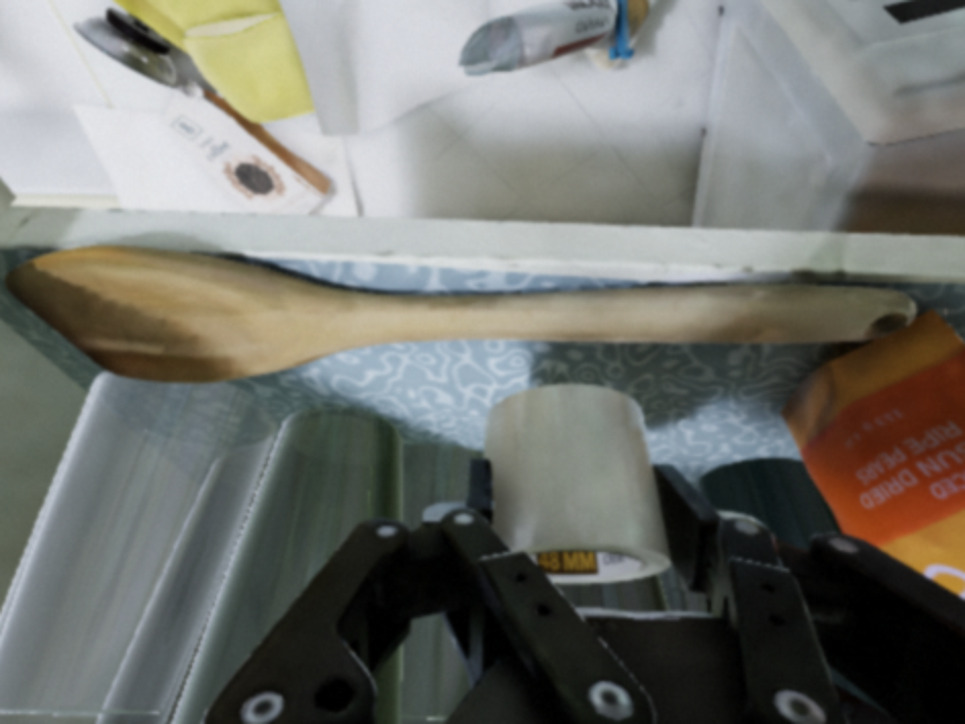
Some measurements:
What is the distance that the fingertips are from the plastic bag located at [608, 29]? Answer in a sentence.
The gap is 299 mm.
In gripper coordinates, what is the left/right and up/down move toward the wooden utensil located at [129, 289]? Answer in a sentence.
The gripper should go 150 mm to the left and 67 mm up.
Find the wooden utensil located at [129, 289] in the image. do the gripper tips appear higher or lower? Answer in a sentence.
The gripper tips are lower in the image.
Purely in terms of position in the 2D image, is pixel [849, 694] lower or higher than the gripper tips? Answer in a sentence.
In the 2D image, pixel [849, 694] appears lower than the gripper tips.
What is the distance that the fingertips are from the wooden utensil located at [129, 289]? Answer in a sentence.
The gap is 165 mm.
